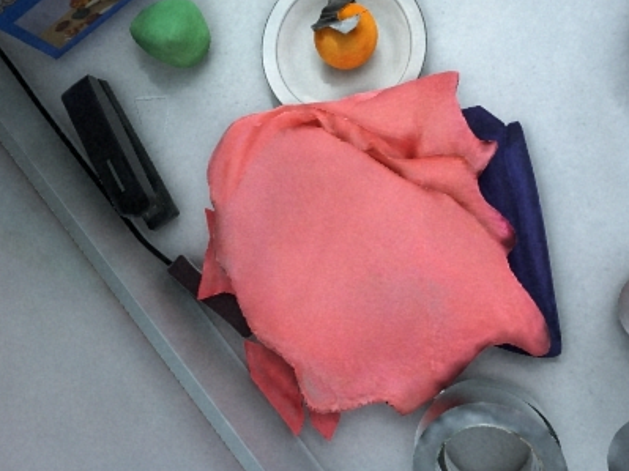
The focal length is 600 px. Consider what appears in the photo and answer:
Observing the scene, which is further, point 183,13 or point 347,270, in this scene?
point 183,13

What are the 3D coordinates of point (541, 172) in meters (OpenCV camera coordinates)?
(0.202, -0.055, 0.545)

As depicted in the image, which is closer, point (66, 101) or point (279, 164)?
point (279, 164)

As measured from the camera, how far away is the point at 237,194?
0.514 meters

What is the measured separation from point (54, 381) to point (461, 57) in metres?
0.439

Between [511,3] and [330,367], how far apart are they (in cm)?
36.4

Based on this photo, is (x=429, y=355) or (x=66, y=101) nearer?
(x=429, y=355)

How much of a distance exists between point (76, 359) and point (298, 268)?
196 millimetres

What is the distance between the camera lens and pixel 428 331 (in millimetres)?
510

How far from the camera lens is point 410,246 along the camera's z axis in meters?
0.507

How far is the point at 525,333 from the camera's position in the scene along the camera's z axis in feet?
1.635

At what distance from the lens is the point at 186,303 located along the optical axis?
0.594m

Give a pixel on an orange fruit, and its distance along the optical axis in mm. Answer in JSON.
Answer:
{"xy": [346, 35], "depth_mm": 534}

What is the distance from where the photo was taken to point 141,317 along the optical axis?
507 millimetres

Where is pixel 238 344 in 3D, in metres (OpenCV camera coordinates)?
(-0.076, 0.110, 0.593)

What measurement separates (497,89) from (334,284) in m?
0.233

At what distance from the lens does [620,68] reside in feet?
1.761

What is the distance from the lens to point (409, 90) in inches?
21.31
